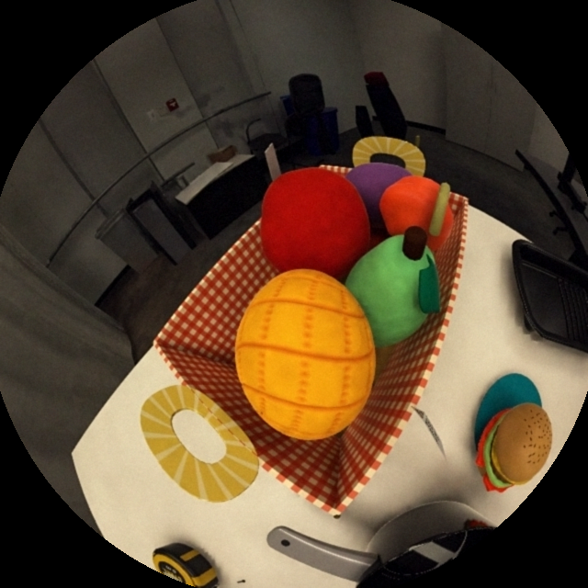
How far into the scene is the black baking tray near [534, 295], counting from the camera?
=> 15.3 centimeters
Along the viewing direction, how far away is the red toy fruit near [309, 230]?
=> 11.5 centimeters
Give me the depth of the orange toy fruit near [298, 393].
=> 6.7 centimeters
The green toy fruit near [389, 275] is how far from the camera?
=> 9.3 centimeters
